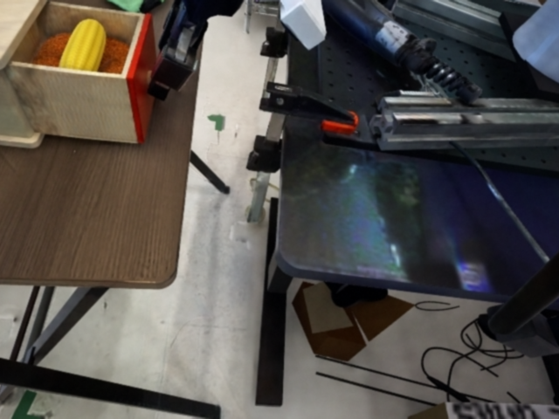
Question: is the spot at pixel (191, 334) further away than 50 centimetres from cam
Answer: Yes.

Question: is the yellow toy corn at (90, 37) further away than 18 centimetres from cam
Answer: Yes.

Question: is the spot at pixel (26, 73) further away than 20 centimetres from cam
Answer: Yes.

Question: is the spot at pixel (269, 61) further away than 30 centimetres from cam
Answer: Yes.

Question: is the spot at pixel (252, 327) further away than 50 centimetres from cam
Answer: Yes.

Question: is the spot at pixel (489, 54) further away than 34 centimetres from cam
Answer: Yes.

Question: Tell me the distance between the camera and the spot at pixel (460, 409). In cm, please. Roughly is fine. Write numbers in words.
Answer: Eighty-three centimetres.

